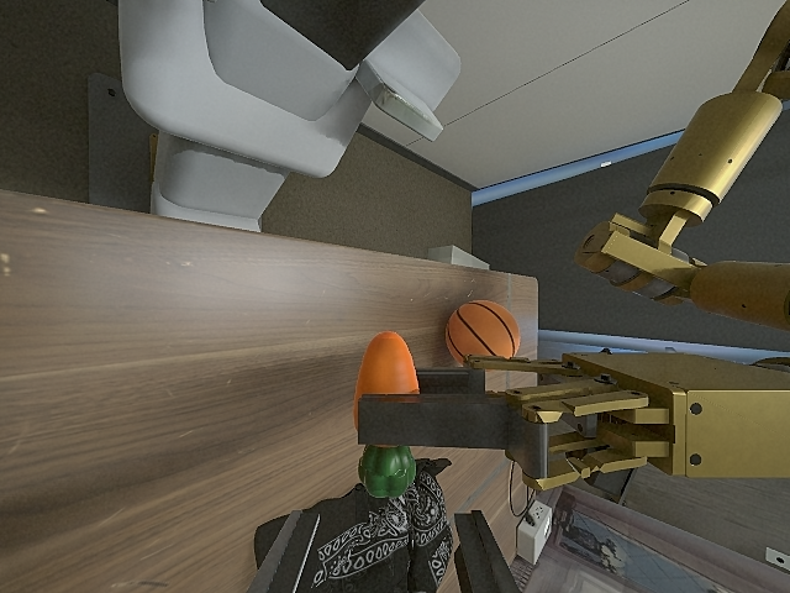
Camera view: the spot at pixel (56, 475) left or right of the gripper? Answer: That's left.
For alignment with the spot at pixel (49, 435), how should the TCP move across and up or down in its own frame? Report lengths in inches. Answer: Go 8.4 in to the left and 0.6 in up.
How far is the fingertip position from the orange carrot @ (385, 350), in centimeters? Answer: I estimate 7.9 cm.
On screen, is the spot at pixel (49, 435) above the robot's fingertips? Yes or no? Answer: Yes.
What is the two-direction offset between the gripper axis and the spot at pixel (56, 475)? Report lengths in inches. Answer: In gripper coordinates, pointing the fingers straight at the spot at pixel (56, 475) calls for a shift of 8.3 in to the left and 0.4 in down.
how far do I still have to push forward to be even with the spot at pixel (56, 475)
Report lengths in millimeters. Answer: Around 52 mm to go.
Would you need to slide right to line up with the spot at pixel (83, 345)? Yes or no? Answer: no
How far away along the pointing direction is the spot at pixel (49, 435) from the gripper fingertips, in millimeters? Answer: The spot at pixel (49, 435) is 50 mm ahead.
